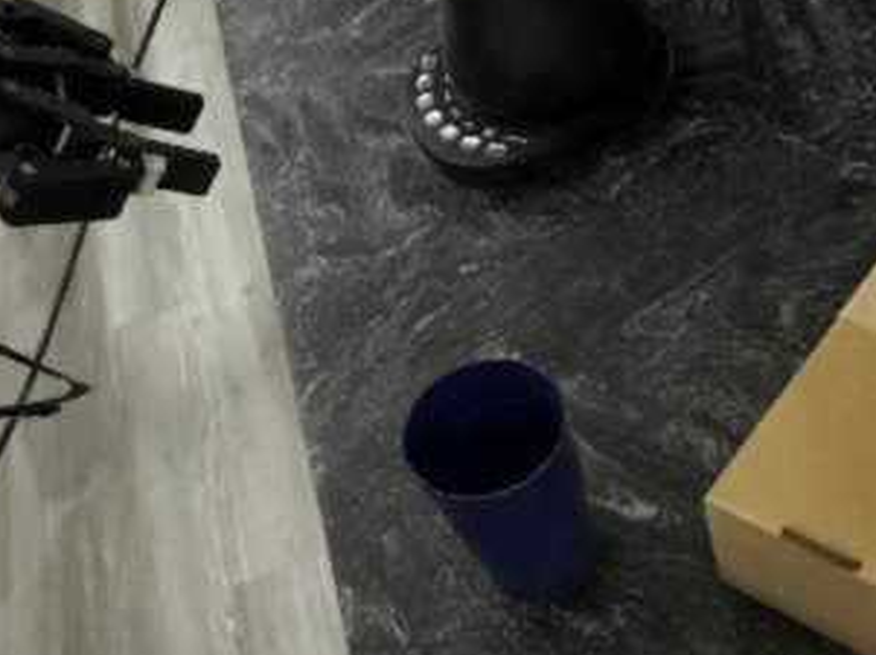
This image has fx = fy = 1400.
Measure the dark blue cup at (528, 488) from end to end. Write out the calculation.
Actual span ≈ 13.2 cm
Edge pixels: (442, 373), (590, 570)
Span in pixels = √((590 - 442)² + (570 - 373)²) = 246 px
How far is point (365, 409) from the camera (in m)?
0.851
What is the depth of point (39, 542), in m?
2.020
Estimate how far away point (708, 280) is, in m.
0.832
